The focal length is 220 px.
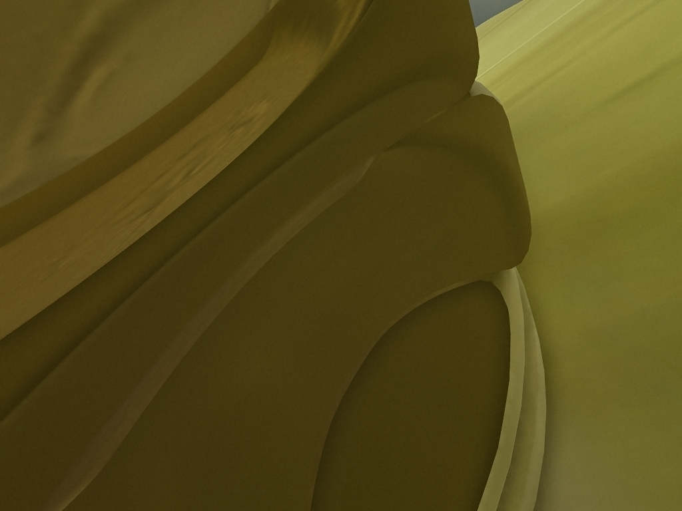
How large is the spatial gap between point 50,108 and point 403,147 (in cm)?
4.4

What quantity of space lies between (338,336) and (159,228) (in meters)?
0.069

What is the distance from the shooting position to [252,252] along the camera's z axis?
0.017m

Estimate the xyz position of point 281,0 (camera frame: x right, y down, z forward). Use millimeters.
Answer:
(-3, -14, 12)

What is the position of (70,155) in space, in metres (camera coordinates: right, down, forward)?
(-0.032, -0.012, 0.027)

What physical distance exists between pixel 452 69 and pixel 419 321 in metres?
0.024

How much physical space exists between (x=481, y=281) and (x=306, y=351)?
0.067ft

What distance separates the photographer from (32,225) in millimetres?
13

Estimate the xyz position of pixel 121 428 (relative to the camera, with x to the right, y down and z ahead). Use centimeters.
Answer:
(-1.2, 0.9, 1.2)

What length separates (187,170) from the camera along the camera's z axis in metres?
0.025

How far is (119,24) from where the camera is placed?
0.017m

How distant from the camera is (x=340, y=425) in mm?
23

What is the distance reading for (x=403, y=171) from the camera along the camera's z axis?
35mm

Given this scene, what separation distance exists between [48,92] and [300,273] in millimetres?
27

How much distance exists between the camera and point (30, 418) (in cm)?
2.2

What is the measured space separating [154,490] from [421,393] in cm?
2.4

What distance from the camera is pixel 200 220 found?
6.9cm

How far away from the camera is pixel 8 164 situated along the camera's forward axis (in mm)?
21
